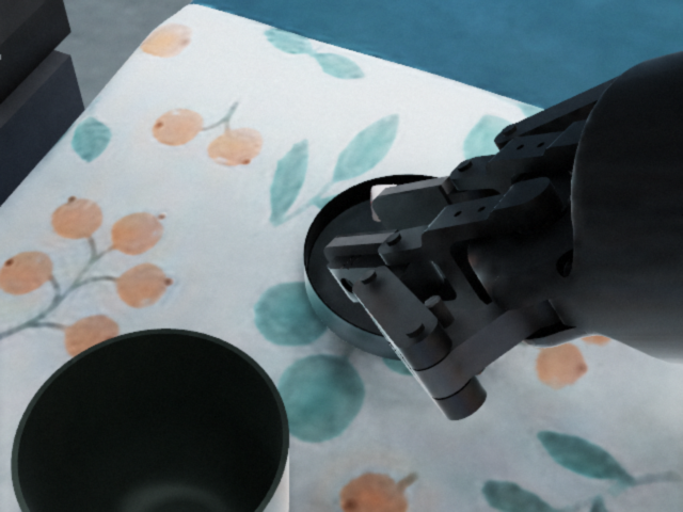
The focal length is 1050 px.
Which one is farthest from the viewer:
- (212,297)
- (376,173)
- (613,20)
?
(613,20)

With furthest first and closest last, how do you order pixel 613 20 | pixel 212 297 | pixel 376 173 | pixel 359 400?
pixel 613 20, pixel 376 173, pixel 212 297, pixel 359 400

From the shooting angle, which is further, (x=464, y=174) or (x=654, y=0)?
(x=654, y=0)

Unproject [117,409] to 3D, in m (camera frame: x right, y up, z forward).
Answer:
(-0.072, -0.049, 0.338)

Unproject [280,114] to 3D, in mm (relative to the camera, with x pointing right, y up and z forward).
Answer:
(-28, 64, 478)

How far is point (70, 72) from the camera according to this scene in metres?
0.517

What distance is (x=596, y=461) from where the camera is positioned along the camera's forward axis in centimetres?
36.6

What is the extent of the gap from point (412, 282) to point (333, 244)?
1.89 inches

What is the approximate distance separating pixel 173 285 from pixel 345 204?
78 mm

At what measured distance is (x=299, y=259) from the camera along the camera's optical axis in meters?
0.424

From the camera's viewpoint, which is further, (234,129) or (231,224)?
(234,129)

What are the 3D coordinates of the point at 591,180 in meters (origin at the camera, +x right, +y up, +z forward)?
(0.055, 0.017, 0.231)

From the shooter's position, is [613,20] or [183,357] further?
[613,20]

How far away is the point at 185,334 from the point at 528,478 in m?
0.131

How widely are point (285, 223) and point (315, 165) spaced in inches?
1.39

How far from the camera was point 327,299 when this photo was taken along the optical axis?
407mm

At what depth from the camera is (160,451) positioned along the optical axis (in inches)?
13.97

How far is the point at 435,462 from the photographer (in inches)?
14.41

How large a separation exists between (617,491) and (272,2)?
0.300 m

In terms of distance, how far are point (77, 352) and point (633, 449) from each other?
0.205 meters

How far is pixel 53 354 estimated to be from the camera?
39.4 centimetres

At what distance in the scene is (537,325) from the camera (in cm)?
25.8

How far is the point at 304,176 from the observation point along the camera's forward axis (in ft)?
1.487
